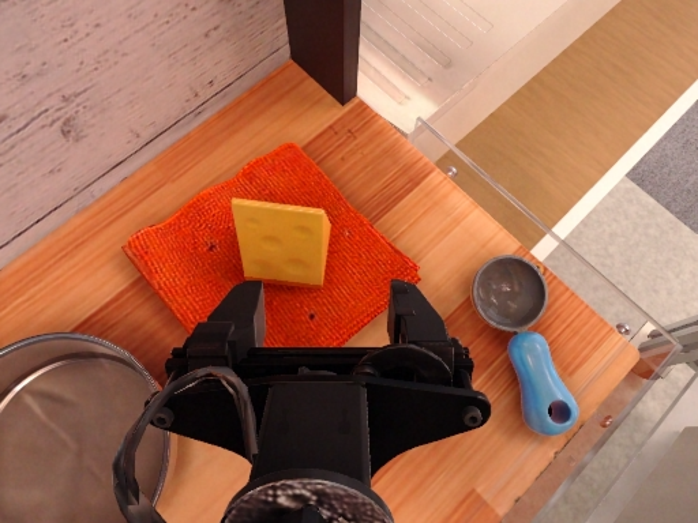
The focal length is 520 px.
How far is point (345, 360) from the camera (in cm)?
16.9
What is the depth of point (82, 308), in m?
0.256
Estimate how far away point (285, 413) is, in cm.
13.7
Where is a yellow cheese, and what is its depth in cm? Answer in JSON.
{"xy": [276, 247], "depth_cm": 23.0}
